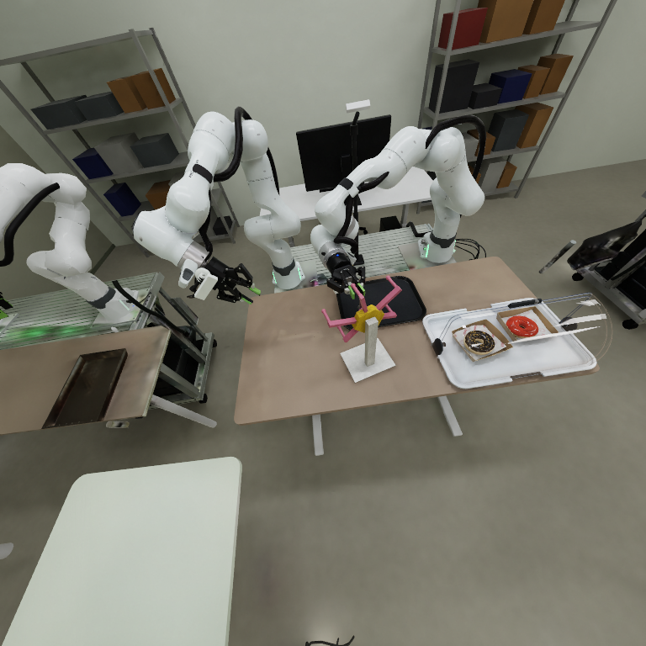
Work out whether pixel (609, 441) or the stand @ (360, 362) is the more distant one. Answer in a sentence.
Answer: Pixel (609, 441) lies farther out.
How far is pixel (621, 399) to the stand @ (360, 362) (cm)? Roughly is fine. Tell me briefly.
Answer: Estimated: 186 centimeters.
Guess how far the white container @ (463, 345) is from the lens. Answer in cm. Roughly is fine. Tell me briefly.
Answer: About 69 centimeters.
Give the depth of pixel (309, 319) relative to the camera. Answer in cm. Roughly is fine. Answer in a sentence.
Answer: I'd say 103 centimeters.
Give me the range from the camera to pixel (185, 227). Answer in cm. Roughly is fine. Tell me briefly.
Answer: Roughly 64 centimeters.
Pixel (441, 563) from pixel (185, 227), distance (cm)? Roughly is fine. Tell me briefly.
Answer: About 179 centimeters apart.
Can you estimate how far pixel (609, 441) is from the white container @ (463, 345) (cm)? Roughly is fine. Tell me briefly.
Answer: Approximately 153 centimeters.
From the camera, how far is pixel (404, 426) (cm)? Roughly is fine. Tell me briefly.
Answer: 155 centimeters from the camera.
